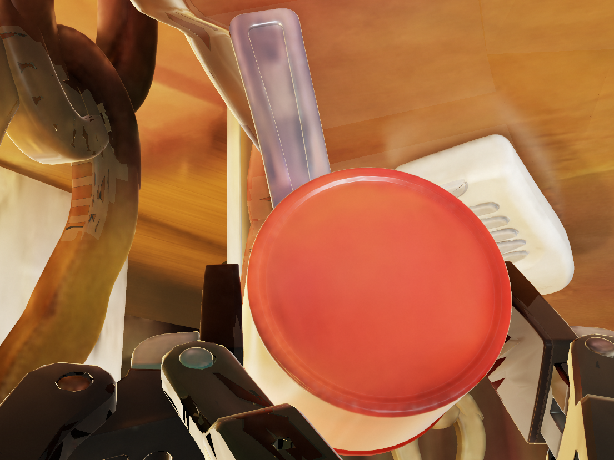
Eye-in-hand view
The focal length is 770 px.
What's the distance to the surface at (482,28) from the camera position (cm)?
About 23.7 centimeters.

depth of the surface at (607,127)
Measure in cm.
About 29.1 centimeters.

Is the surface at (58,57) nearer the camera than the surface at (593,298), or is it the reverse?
The surface at (58,57).

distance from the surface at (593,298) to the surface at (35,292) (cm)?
About 31.5 centimeters.

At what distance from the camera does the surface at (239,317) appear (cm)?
About 13.8 centimeters.

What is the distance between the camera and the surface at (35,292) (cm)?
About 37.1 centimeters.

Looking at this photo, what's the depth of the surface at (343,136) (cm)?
About 28.8 centimeters.

